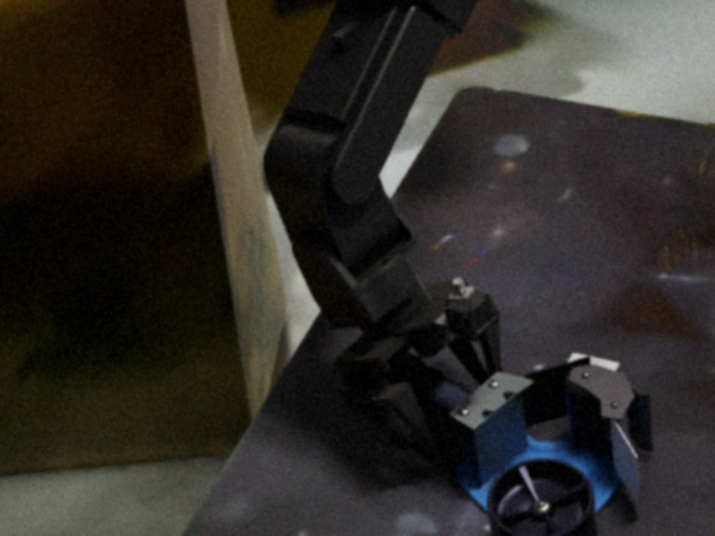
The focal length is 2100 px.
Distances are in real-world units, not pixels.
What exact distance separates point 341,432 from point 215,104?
0.746 m

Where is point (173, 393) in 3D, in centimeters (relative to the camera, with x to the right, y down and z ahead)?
(-22.4, 15.4, 256.1)

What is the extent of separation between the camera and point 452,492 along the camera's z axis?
1.561m

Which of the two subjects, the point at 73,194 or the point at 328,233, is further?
the point at 73,194

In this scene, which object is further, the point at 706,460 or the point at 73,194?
the point at 73,194

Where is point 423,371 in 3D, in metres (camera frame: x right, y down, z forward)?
(0.050, 0.078, 1.584)

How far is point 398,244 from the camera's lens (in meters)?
1.547

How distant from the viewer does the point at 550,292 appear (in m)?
1.701

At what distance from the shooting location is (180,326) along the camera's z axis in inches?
97.22

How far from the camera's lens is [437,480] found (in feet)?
5.155

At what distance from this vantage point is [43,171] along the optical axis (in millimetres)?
2285

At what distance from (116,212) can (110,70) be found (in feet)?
0.687

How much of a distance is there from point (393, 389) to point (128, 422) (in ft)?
3.695

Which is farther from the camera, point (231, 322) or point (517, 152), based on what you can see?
point (231, 322)

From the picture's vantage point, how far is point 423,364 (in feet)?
5.222

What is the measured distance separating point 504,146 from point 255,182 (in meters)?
0.793

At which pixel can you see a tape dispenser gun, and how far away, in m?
[504, 466], 1.565 m

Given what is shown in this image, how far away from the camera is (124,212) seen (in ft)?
7.633
